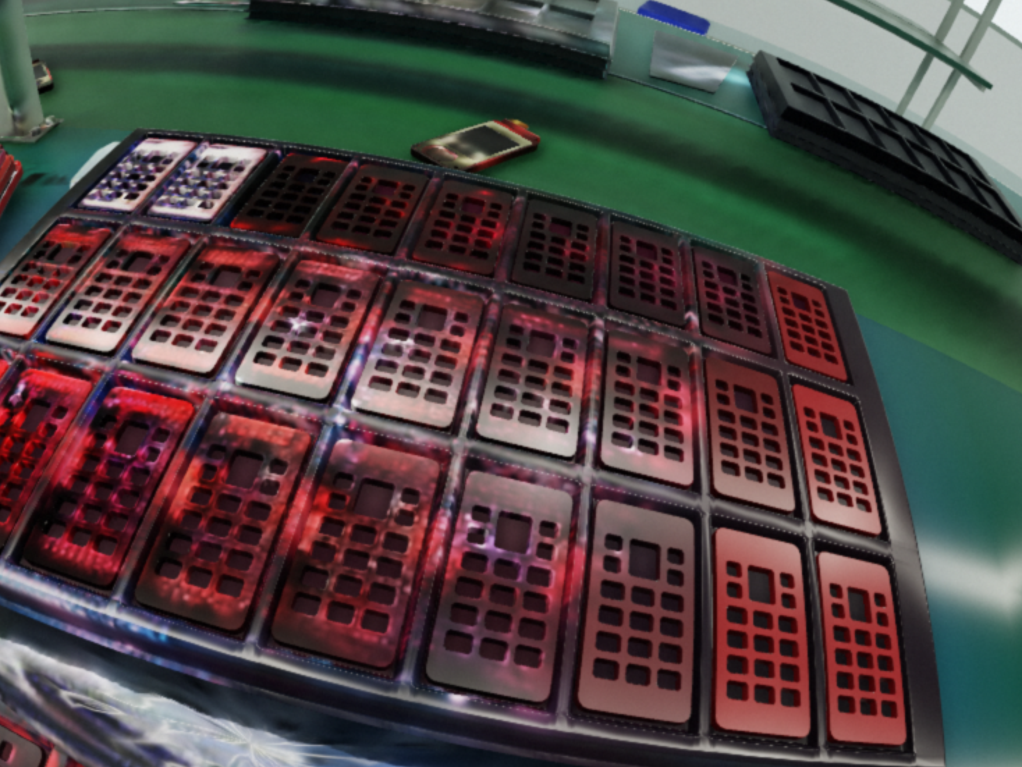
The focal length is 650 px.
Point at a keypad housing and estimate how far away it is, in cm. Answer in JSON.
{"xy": [375, 657], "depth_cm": 25.0}
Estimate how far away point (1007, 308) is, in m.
0.590
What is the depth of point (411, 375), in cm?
33.9
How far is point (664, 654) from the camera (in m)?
0.277
